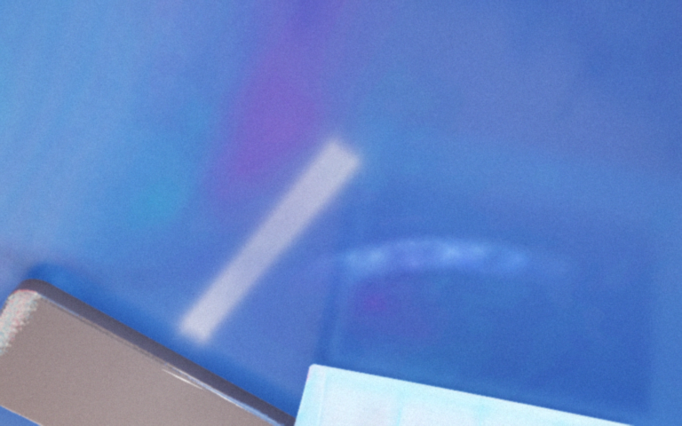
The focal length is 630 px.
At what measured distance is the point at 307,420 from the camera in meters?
0.147

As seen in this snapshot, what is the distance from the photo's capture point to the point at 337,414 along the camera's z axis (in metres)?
0.214

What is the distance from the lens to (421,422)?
21.4cm

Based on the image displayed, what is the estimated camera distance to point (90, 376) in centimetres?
22.3

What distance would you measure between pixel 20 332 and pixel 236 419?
0.260 feet

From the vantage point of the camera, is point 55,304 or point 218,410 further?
point 218,410

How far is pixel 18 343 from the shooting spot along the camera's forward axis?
217 mm

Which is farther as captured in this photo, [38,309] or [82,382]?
[82,382]

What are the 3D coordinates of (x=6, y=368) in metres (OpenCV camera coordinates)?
(-0.120, 0.056, 0.227)

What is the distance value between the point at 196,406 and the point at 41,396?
0.196 ft

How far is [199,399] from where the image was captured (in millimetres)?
223

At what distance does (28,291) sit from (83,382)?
43 millimetres

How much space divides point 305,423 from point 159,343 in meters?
0.092

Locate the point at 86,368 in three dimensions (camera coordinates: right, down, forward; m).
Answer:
(-0.089, 0.054, 0.221)

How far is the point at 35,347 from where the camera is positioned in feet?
0.714

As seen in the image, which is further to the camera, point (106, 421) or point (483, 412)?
point (106, 421)

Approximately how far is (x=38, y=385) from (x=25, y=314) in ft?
0.123

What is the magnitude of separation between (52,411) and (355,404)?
0.117 meters

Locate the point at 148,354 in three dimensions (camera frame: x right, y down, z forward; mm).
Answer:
(-65, 48, 214)

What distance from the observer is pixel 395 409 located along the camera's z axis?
0.214 metres

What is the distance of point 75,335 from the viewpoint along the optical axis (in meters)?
0.211
